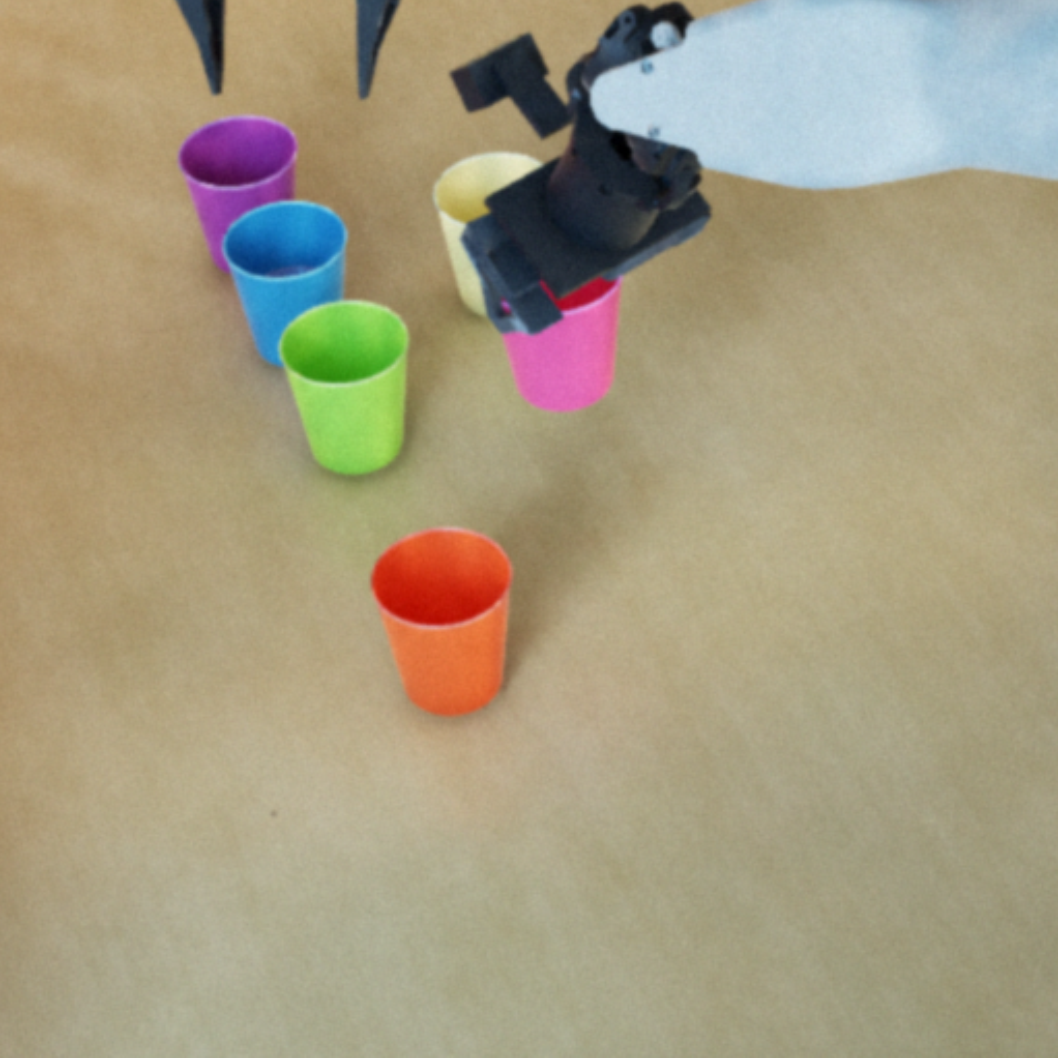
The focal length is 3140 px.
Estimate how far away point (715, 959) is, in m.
1.564
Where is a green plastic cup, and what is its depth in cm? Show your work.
Location: (328, 379)
Edges: (343, 300), (343, 473)
Span in the image = 473 − 300 = 173 px
True span ≈ 10.2 cm
Distance = focal length × true span / span in the image = 3140 × 10.2 / 173 = 185.1 cm
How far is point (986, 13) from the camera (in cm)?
135.9
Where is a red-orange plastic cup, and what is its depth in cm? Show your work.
Location: (466, 603)
Edges: (441, 527), (441, 713)
Span in the image = 713 − 527 = 186 px
True span ≈ 10.0 cm
Distance = focal length × true span / span in the image = 3140 × 10.0 / 186 = 168.8 cm
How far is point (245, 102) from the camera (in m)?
2.153
